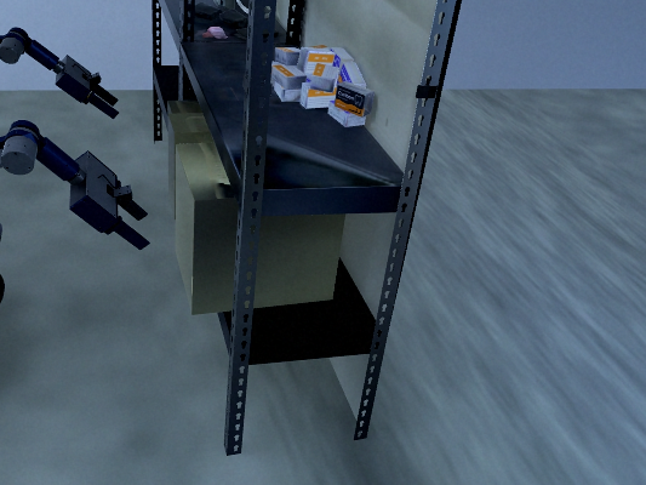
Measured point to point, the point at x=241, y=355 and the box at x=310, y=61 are 0.73 m apart.
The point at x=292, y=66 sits 1.76 m from the camera.
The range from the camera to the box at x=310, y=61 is 1.71 m.
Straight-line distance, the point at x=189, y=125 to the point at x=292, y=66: 0.32 m.
